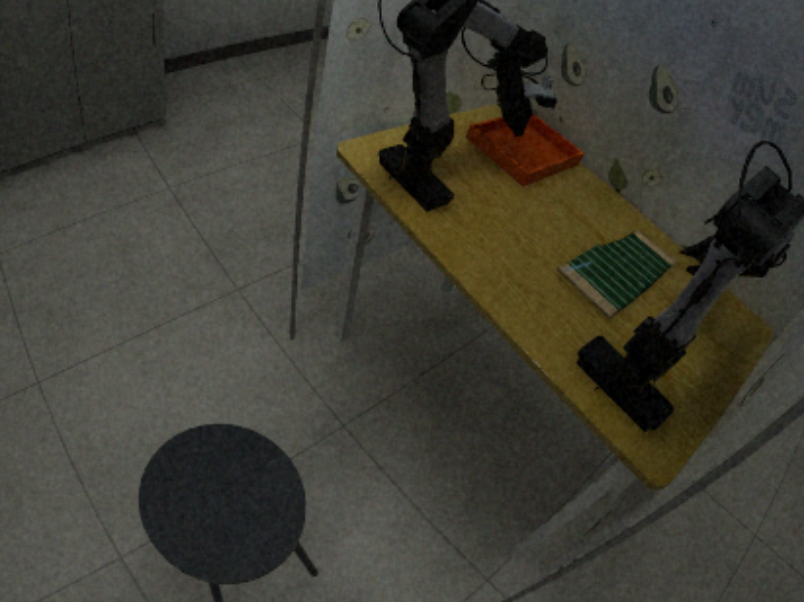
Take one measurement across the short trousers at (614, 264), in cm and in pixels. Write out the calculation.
Real size: about 14.8 cm
Opposite edges: (596, 246), (643, 293)
Size in the image = sqrt((643 - 596)^2 + (293 - 246)^2) = 66 px
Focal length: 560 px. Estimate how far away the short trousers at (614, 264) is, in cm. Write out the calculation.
Depth = focal length * real size / size in the image = 560 * 14.8 / 66 = 125.6 cm
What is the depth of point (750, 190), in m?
0.710
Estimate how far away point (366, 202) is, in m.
1.369
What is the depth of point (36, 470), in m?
1.121
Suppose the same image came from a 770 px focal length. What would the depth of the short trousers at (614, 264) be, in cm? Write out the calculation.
Depth = focal length * real size / size in the image = 770 * 14.8 / 66 = 172.7 cm
